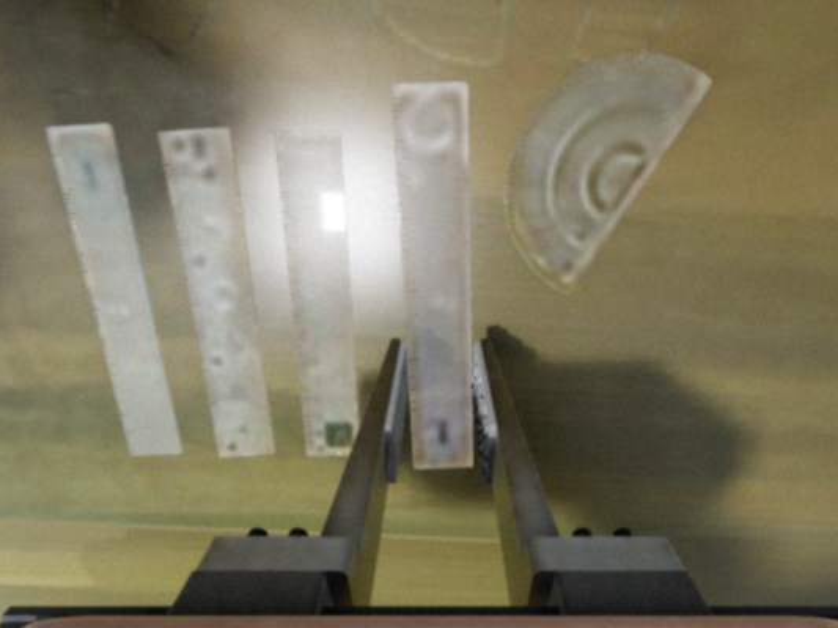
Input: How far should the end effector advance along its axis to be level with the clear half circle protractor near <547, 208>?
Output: 35 millimetres ahead.
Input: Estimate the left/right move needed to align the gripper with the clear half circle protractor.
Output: Probably 48 millimetres to the right.
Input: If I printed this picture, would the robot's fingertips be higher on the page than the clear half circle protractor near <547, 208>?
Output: No.
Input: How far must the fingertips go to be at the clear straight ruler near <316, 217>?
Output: The gap is 86 millimetres.
